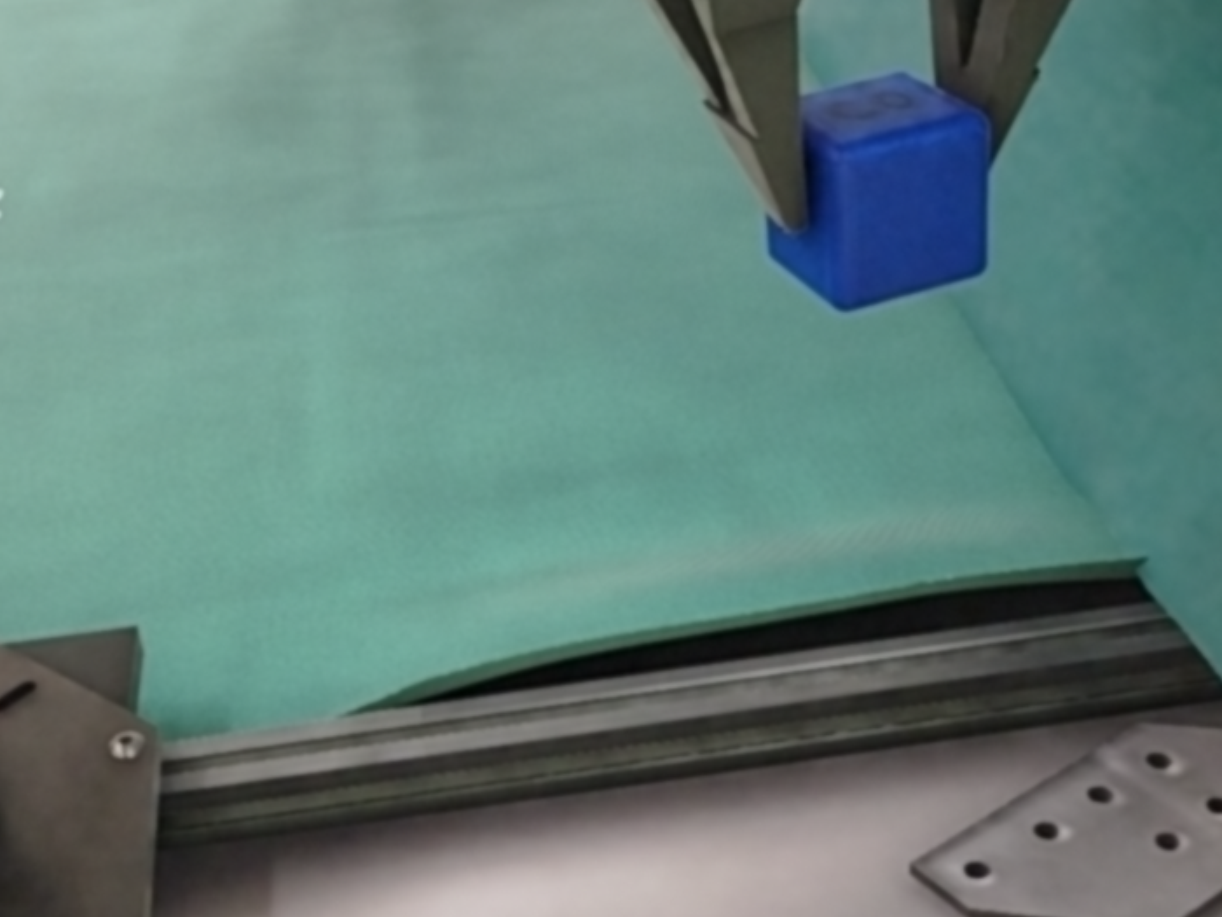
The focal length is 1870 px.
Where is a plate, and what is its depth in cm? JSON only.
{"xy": [1111, 893], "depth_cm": 42.1}
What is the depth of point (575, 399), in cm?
64.0
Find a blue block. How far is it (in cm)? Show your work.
Position in the image: (905, 193)
Edge pixels: (877, 77), (877, 305)
Apparent span = 305 - 77 = 228 px
True span ≈ 5.5 cm
Distance = focal length × true span / apparent span = 1870 × 5.5 / 228 = 45.1 cm
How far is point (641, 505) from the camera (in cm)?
57.9
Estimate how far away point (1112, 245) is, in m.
0.57
